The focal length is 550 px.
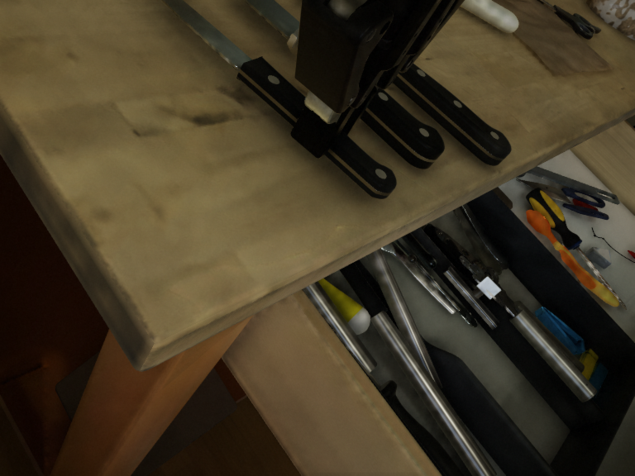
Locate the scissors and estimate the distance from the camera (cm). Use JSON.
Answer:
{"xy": [558, 195], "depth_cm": 81.6}

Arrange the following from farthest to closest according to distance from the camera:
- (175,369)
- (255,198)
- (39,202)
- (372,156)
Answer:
1. (175,369)
2. (372,156)
3. (255,198)
4. (39,202)

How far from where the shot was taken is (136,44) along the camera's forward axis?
289 mm

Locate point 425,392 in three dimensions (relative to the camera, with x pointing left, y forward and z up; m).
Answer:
(-0.088, 0.450, -0.126)

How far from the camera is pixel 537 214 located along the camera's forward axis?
735 millimetres

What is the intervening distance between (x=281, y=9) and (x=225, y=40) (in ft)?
0.235

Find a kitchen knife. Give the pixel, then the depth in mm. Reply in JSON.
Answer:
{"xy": [479, 141], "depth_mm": 375}

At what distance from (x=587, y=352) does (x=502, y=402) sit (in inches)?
6.22

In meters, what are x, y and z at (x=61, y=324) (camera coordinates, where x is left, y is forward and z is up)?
(0.385, 0.828, -0.130)

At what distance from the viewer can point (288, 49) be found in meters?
0.356

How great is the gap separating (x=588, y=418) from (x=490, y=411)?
0.130 metres

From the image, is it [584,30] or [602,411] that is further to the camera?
[584,30]

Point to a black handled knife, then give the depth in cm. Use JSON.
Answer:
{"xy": [265, 81], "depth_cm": 29.3}

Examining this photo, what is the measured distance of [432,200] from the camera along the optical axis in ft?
1.081

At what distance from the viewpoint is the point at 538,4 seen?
68.9 cm

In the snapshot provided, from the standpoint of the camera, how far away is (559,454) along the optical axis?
50.6 cm

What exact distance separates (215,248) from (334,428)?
19.6 centimetres

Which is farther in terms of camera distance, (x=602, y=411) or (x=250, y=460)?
(x=250, y=460)

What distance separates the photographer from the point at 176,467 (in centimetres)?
103.3

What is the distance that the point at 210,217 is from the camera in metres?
0.243

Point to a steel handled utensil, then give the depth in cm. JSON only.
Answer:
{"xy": [459, 432], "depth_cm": 44.3}
